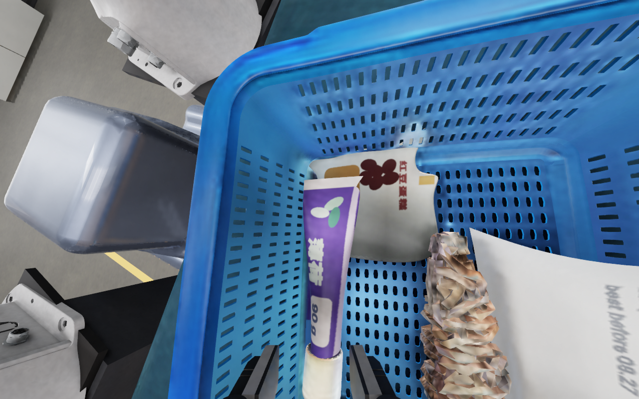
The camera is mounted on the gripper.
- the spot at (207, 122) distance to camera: 4.6 inches
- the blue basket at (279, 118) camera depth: 5.7 inches
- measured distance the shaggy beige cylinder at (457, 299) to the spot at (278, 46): 7.0 inches
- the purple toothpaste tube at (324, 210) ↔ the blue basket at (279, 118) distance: 3.1 inches
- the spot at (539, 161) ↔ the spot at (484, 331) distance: 5.2 inches
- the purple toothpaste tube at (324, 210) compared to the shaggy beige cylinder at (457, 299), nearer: the shaggy beige cylinder
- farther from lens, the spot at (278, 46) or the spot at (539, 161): the spot at (539, 161)
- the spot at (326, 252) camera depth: 6.4 inches
